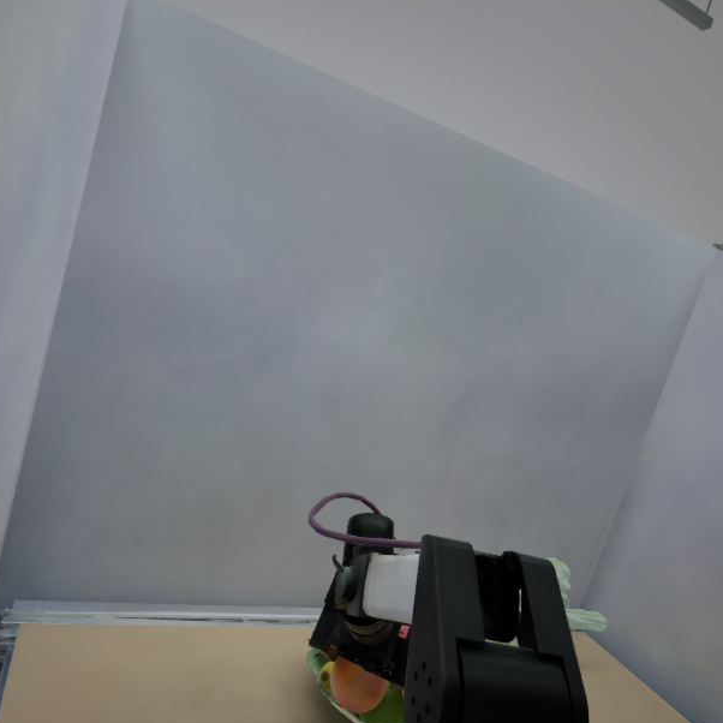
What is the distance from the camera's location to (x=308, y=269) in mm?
959

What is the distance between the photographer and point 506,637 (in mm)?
394

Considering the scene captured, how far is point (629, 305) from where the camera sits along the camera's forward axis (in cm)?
123.0

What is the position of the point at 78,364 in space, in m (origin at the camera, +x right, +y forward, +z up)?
(-0.421, 0.863, -0.004)

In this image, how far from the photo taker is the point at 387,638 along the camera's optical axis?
702 mm

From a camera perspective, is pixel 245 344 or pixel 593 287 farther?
pixel 593 287

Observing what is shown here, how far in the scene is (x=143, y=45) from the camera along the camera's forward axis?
0.808 meters

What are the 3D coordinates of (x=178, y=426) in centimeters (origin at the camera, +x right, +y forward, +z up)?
(-29.6, 93.5, -10.6)

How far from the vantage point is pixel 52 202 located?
0.545m

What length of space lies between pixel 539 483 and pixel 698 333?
49.4 cm

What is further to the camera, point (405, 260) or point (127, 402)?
point (405, 260)

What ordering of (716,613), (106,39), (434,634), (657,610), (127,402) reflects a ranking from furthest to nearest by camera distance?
(657,610) → (716,613) → (127,402) → (106,39) → (434,634)

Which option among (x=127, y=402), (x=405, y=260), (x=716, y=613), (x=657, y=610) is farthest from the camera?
(x=657, y=610)

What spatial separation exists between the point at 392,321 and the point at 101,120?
21.51 inches

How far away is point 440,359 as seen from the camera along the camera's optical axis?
1086 mm

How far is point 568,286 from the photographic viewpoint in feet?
3.808

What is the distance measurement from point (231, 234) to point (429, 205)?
35.2 cm

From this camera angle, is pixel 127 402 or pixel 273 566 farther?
pixel 273 566

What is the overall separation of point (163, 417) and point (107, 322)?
171mm

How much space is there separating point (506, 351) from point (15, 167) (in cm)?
93.3

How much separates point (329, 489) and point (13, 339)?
2.139 ft

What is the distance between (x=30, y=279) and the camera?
525 millimetres

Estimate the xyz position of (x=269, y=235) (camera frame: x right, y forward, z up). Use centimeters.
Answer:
(-14.8, 92.5, 20.2)
